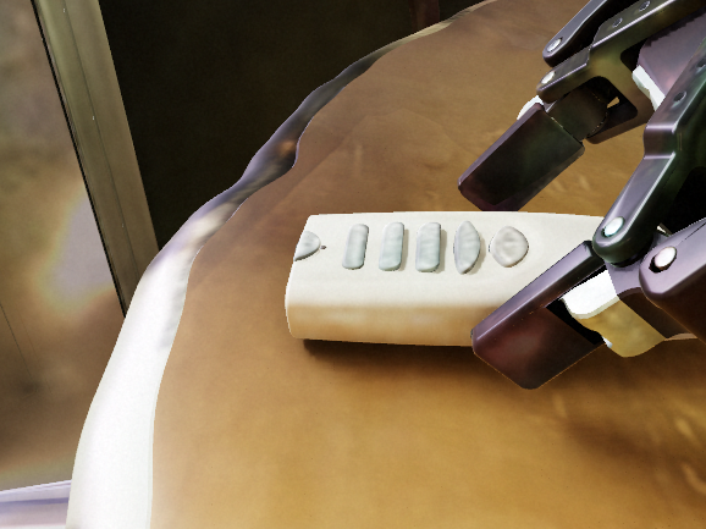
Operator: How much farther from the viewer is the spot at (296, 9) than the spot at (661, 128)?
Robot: approx. 84.8 cm
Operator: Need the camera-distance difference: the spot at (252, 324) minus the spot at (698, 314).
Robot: approx. 9.2 cm
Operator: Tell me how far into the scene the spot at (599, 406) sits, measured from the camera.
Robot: approx. 17.7 cm
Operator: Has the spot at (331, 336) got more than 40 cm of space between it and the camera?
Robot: no
